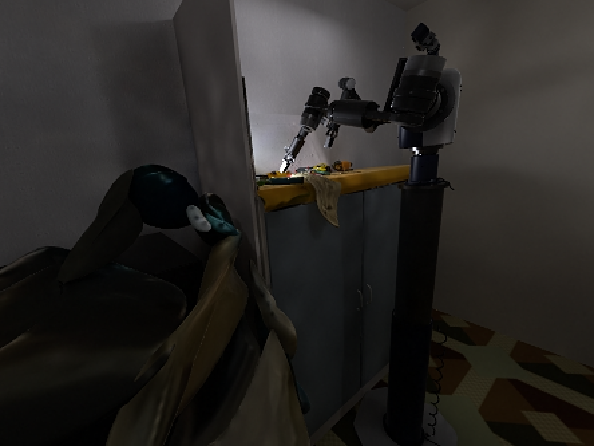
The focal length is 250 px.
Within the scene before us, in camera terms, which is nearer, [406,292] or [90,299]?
[90,299]

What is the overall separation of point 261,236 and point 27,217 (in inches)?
34.62

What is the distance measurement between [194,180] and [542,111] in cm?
232.7

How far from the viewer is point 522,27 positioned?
1.956 meters

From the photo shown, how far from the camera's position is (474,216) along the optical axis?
2343mm

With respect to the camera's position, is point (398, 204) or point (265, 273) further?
point (398, 204)

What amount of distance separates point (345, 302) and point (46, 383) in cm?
128.7

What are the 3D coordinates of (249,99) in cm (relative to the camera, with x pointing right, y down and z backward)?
(-29.7, -68.3, -140.2)

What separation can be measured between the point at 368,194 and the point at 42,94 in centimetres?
145.1

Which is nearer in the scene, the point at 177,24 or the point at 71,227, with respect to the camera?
the point at 71,227

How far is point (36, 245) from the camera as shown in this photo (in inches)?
31.89

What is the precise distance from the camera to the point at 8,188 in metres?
0.749

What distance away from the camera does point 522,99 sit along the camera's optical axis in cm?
201.9

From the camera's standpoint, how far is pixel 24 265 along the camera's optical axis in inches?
16.19

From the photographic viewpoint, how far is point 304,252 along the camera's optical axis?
1108 millimetres

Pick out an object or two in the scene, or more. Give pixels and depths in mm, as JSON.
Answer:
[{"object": "beige cloth sheet", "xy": [327, 186], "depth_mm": 1131}]

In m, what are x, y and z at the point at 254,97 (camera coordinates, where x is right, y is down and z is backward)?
(-0.270, -0.707, -1.425)

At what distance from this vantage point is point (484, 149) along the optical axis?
2.211m
